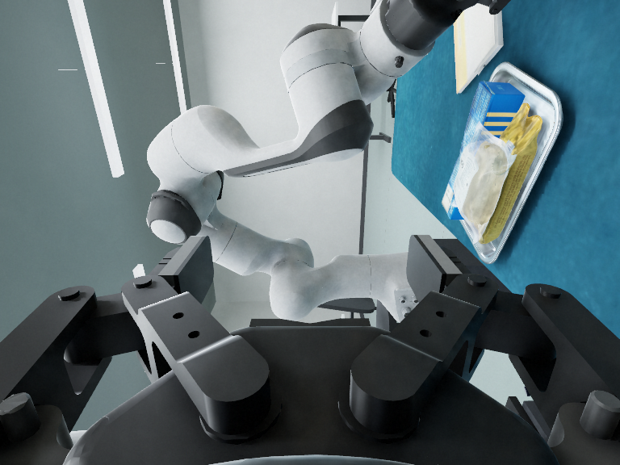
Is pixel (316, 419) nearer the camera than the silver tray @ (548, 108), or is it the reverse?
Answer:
Pixel (316, 419) is closer to the camera.
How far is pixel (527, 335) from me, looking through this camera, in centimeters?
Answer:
10 cm or so.
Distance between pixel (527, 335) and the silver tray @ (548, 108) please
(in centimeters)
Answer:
I get 43 cm.
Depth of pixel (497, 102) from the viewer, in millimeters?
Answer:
Pixel (497, 102) sits about 465 mm away.
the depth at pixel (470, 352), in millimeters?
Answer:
Its depth is about 89 mm.
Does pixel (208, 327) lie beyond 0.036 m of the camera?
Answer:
yes
